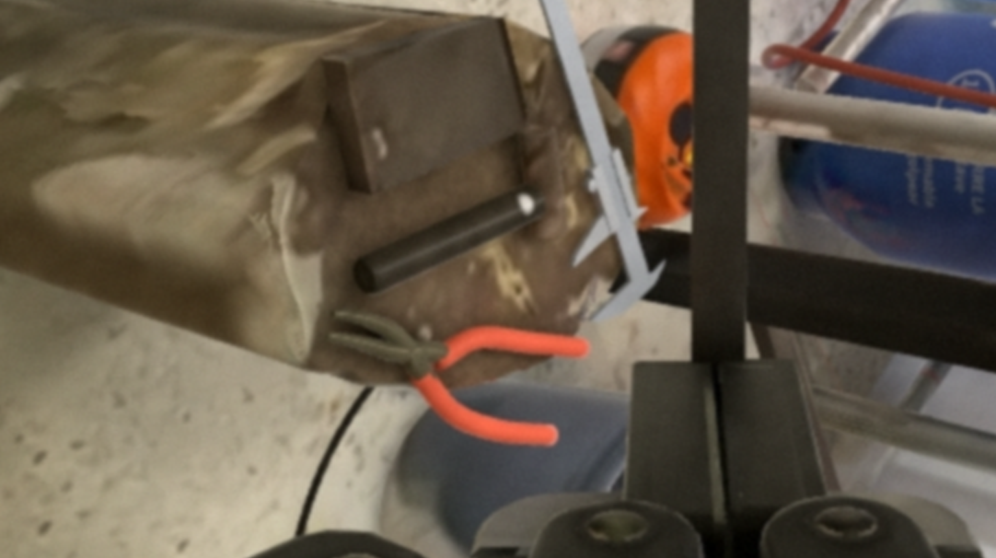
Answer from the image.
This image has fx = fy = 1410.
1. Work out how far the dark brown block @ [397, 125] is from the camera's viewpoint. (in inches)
Around 26.8 in.
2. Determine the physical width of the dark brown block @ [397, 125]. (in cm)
roughly 6.7 cm
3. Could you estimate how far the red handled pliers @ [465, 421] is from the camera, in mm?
The camera is 753 mm from the red handled pliers @ [465, 421].
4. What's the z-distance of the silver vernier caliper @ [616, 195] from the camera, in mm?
Its depth is about 836 mm.
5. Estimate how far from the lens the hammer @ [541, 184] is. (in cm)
About 76.7 cm from the camera.
